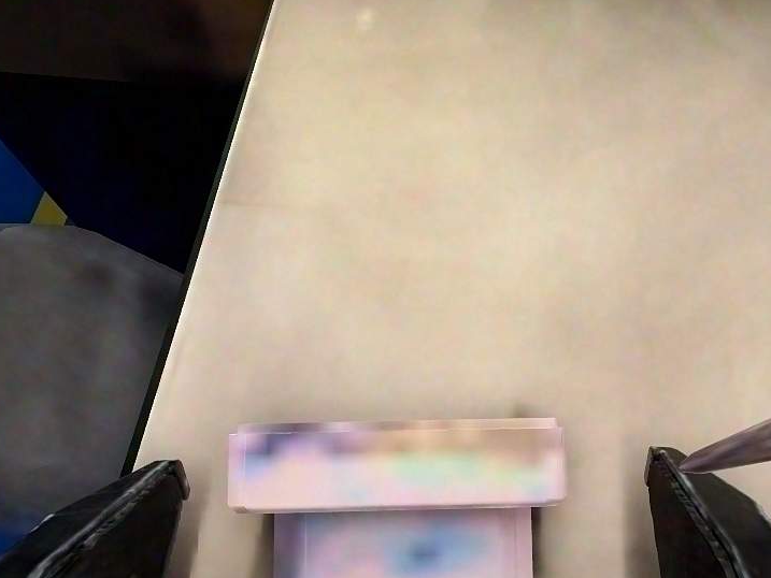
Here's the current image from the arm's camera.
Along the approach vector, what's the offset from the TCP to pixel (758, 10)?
Around 10.7 cm forward.

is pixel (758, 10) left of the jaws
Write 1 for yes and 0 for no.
0

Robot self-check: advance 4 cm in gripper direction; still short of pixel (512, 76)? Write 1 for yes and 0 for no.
1

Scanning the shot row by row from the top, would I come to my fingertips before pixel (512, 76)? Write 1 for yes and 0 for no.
0.

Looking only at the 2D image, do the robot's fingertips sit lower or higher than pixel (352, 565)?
In the 2D image, the robot's fingertips appear higher than pixel (352, 565).

